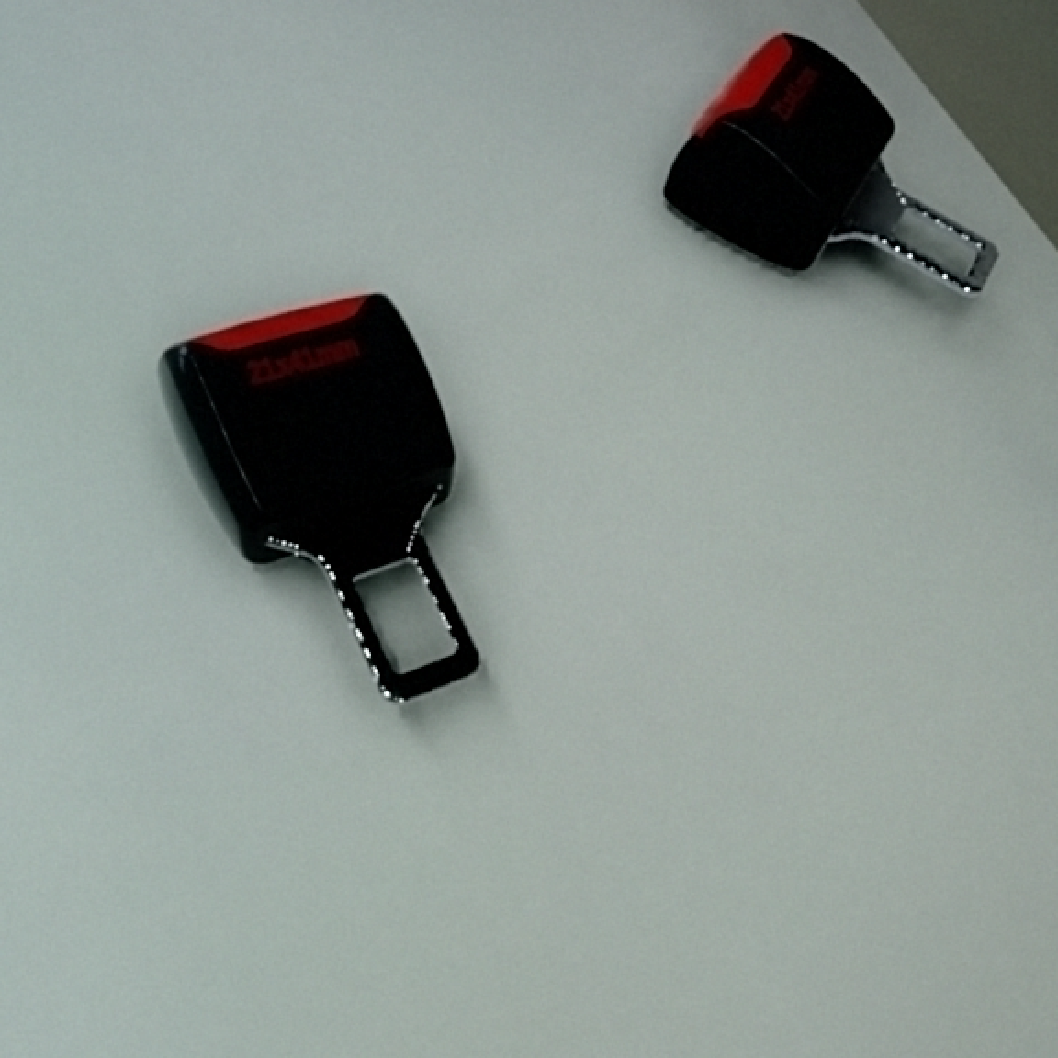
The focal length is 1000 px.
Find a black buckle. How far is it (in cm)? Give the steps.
Pixel: (766, 171)
Edges: (710, 102), (984, 285)
Size in the image = sqrt((984 - 710)^2 + (285 - 102)^2) = 329 px
Real size ≈ 8.6 cm
Depth = focal length * real size / size in the image = 1000 * 8.6 / 329 = 26.1 cm
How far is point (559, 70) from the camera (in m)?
0.284
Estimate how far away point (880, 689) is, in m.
0.230
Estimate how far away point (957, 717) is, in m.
0.232
